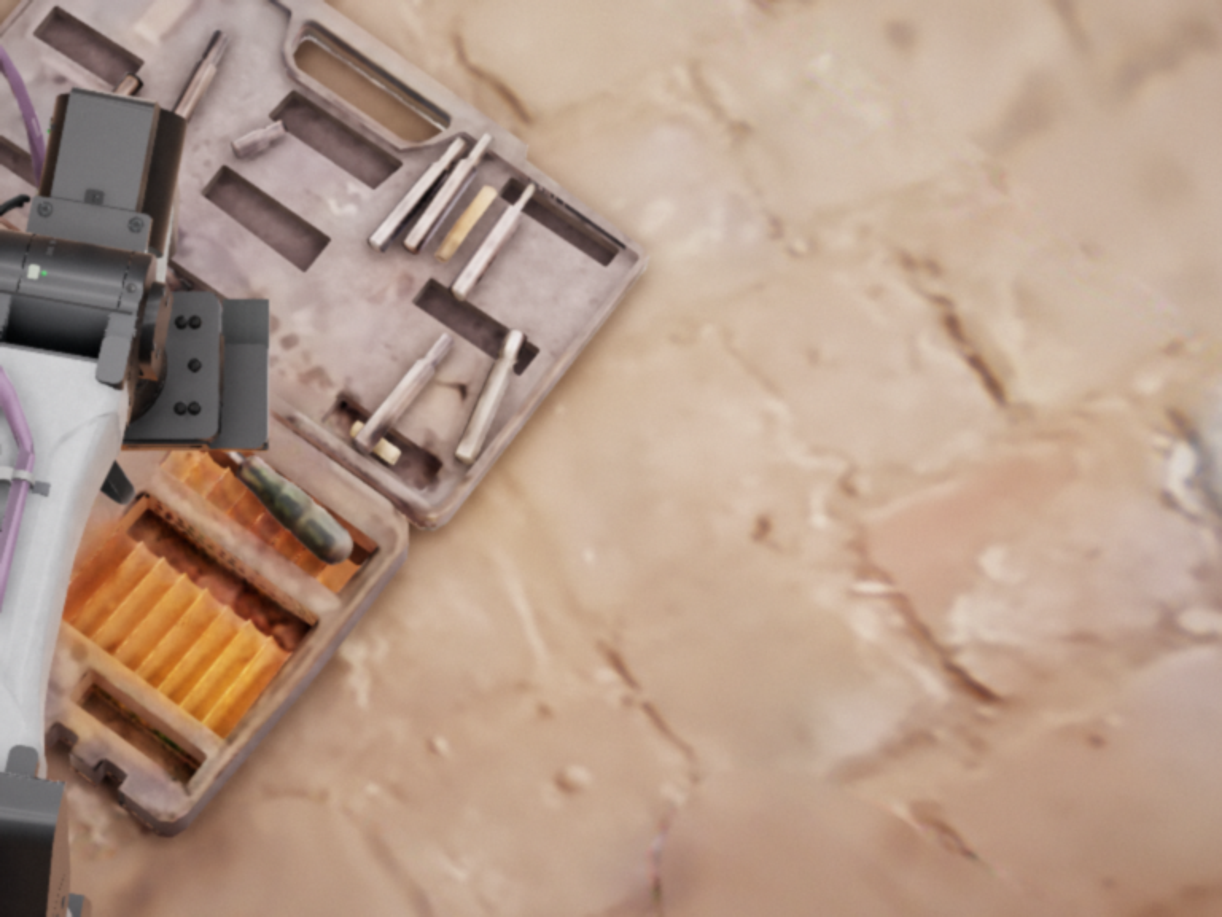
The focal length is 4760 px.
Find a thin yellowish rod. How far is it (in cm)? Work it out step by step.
Position in the image: (460, 226)
Edges: (438, 260), (491, 187)
Size in the image = sqrt((491 - 438)^2 + (260 - 187)^2) = 90 px
Physical size ≈ 4.7 cm
Depth = focal length * physical size / size in the image = 4760 * 4.7 / 90 = 248.6 cm
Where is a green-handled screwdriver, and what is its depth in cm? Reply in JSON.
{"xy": [291, 500], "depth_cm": 233.0}
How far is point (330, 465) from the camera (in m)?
2.35
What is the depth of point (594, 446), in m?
2.39
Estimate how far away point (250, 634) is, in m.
2.33
